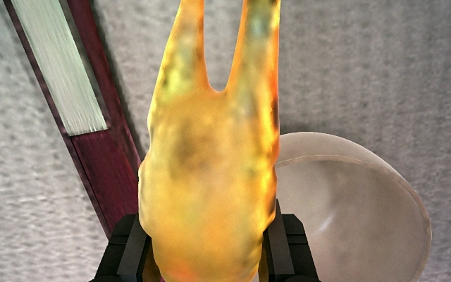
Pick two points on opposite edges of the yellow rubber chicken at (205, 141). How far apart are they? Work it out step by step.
Real span ≈ 3.6 cm
Endpoints: (150, 141), (279, 141)
Span in pixels = 279 − 150 = 129 px
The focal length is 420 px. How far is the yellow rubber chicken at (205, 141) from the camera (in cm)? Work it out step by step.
Distance from the camera = focal length × real span ÷ span in pixels = 420 × 3.6 ÷ 129 = 11.7 cm
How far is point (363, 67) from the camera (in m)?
0.229
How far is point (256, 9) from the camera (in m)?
0.099
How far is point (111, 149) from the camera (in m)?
0.230
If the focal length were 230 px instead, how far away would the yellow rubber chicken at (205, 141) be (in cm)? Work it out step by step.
Distance from the camera = focal length × real span ÷ span in pixels = 230 × 3.6 ÷ 129 = 6.4 cm
